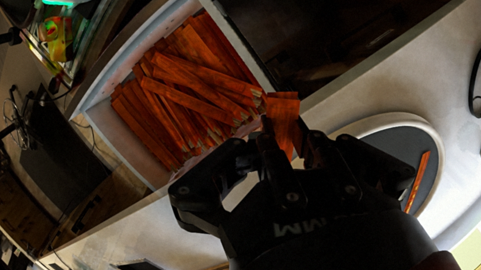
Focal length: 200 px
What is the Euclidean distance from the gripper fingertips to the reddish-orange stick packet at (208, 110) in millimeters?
248 millimeters.
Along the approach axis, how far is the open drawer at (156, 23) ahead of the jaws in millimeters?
163 millimeters.
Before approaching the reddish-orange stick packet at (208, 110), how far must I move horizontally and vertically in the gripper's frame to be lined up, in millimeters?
97 millimeters left, 67 millimeters down.
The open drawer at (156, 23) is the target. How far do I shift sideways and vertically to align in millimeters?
166 millimeters left, 105 millimeters up.
